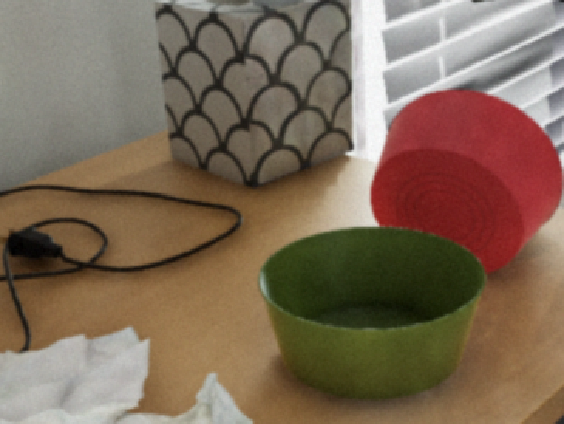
* **proximity winner the green bowl seen at 353,339 vs the patterned tissue box:** green bowl
* **breadth of the green bowl seen at 353,339 (centimetres):** 10.4
* **the black cable seen at 34,246 depth value (centimetres):** 65.0
